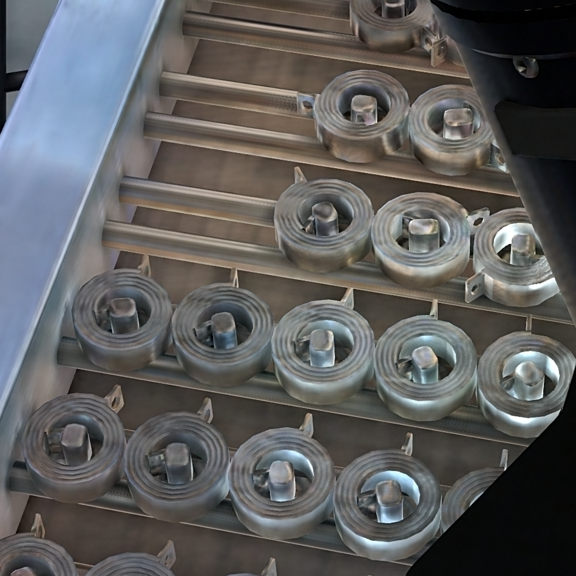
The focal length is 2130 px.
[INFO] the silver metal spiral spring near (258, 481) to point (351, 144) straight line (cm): 9
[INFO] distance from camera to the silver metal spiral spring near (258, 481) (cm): 43
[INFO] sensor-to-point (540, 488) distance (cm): 25
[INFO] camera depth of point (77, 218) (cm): 46
